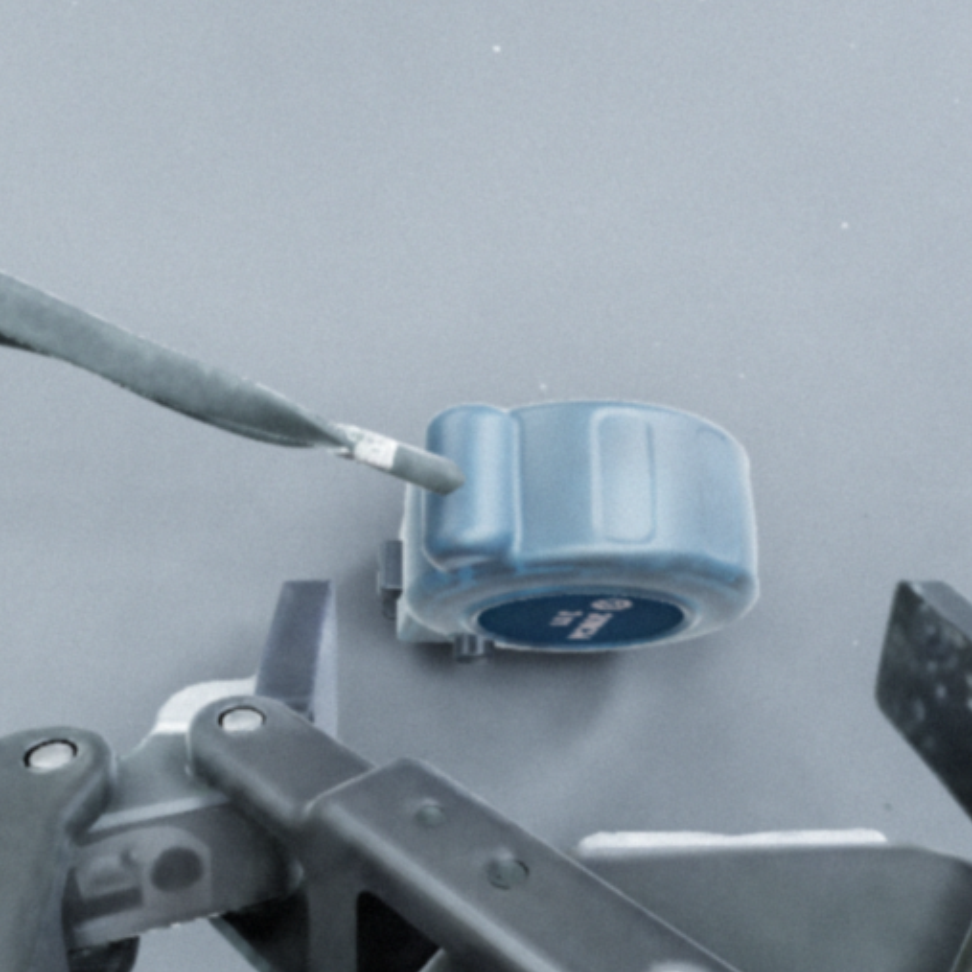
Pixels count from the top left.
[request] Distance from the jaw tips to the surface at 645,384 along the approach axis?
[reply] About 0.071 m.
[request] How far must the end effector travel sideways and vertically to aim directly at the surface at 645,384?
[reply] Correction is 0.023 m to the right and 0.019 m up.
[request] how far to strafe and how far to raise or lower to aim at the surface at 925,796
[reply] I'd say 0.073 m to the right and 0.051 m down.
[request] How far forward, along the gripper's axis, is the surface at 925,796 from the tips of the jaws?
[reply] Roughly 0.013 m ahead of the tips.
